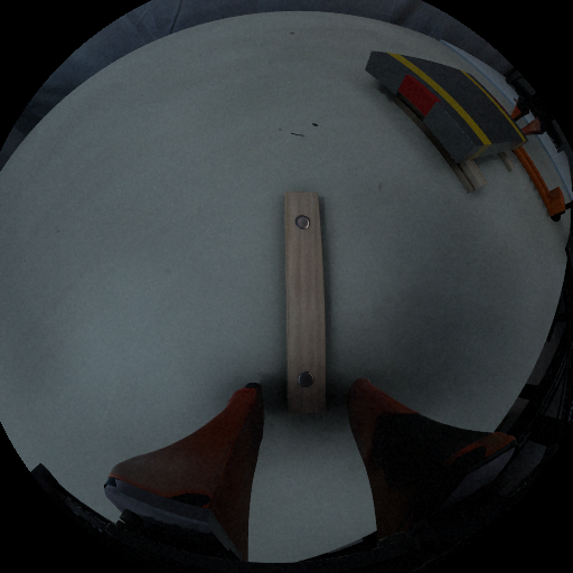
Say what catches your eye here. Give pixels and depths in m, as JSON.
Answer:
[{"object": "wooden stick", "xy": [299, 304], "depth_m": 0.097}, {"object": "grey slab", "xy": [451, 102], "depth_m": 0.091}]

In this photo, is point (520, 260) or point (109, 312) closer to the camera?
point (109, 312)

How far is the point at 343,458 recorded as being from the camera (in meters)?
0.09

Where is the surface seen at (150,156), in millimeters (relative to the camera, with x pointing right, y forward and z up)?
(-93, 111, 90)

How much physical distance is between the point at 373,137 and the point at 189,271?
151mm

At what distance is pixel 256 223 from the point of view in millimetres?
108

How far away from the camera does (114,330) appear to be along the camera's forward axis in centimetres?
9.5

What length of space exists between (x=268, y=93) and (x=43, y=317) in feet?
0.81

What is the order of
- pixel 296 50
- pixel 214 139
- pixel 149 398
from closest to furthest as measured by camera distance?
pixel 149 398, pixel 214 139, pixel 296 50

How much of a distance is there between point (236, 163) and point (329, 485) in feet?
0.66

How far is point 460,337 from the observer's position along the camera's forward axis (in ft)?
0.35

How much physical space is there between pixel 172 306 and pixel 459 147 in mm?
210

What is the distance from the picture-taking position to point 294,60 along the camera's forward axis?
0.445 ft

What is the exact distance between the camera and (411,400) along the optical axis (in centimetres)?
10.1

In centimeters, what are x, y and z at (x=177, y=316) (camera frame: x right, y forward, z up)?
(-5.5, 9.9, -1.5)

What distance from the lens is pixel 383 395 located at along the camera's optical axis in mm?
69

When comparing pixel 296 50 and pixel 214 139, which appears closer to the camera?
pixel 214 139

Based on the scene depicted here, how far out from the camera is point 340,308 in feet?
0.34
